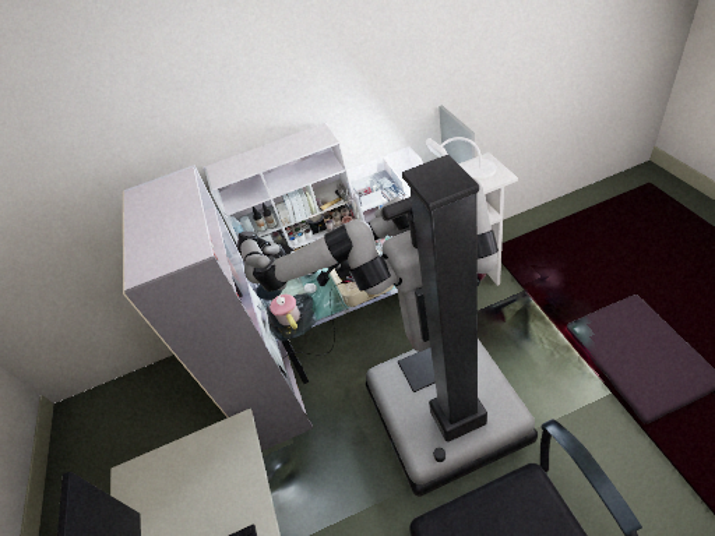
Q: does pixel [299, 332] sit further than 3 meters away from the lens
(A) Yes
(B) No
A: B
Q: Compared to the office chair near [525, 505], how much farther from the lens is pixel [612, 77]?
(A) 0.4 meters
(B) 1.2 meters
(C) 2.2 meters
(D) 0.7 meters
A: D
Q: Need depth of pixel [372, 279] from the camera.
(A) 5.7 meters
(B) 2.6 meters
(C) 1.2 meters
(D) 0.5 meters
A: C
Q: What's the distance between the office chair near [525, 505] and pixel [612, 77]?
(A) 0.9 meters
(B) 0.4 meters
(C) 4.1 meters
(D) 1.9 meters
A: D
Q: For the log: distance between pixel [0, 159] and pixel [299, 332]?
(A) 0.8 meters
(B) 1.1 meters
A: B
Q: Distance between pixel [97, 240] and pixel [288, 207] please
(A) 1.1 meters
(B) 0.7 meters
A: B
